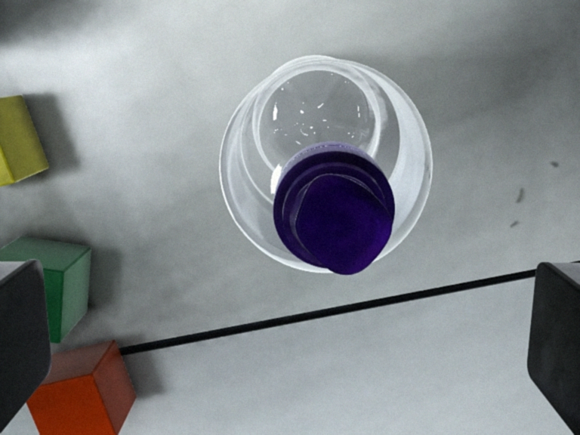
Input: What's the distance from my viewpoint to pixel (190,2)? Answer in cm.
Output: 35.9 cm
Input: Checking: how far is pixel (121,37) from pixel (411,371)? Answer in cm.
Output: 30.1 cm
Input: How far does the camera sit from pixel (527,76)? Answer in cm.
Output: 36.6 cm
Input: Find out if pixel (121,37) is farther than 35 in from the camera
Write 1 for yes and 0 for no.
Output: 0
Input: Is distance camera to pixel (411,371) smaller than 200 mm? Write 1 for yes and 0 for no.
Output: 0
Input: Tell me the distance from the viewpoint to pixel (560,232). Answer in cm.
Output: 39.2 cm
